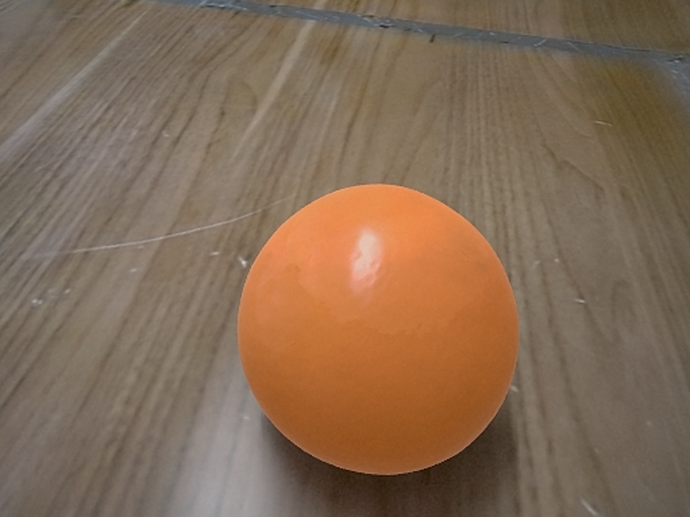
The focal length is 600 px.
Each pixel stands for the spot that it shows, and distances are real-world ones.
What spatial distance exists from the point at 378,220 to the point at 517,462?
0.09 m

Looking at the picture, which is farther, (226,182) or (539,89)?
(539,89)

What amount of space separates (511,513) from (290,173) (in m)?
0.17

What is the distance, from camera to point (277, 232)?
15.4 cm

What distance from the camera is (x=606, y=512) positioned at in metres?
0.17

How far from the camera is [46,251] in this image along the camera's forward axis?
22.9 cm

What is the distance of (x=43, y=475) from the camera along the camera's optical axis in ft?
0.54

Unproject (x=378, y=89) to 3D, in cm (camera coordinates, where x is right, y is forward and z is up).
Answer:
(1.9, 33.9, 9.6)

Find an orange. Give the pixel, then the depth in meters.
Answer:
[409, 297], 0.129 meters

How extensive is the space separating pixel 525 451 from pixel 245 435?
8.4 cm

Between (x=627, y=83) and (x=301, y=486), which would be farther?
(x=627, y=83)

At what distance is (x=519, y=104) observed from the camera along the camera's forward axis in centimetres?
33.5

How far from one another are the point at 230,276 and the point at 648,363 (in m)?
0.15

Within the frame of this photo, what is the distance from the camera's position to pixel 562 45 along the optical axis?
0.40m

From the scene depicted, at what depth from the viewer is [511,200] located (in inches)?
10.62

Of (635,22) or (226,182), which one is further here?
(635,22)

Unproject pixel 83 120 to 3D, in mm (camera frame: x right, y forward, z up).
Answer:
(-131, 298, 69)

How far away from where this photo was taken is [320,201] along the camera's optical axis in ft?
0.50
